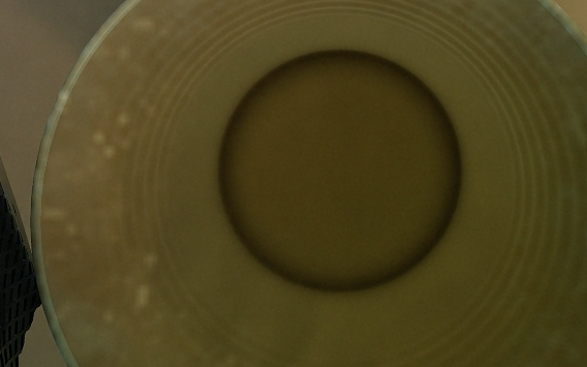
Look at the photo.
depth of the surface at 198,62: 153 millimetres.
distance camera to the surface at 185,301: 159 millimetres.
range the surface at 198,62 to the surface at 185,301: 40 millimetres.
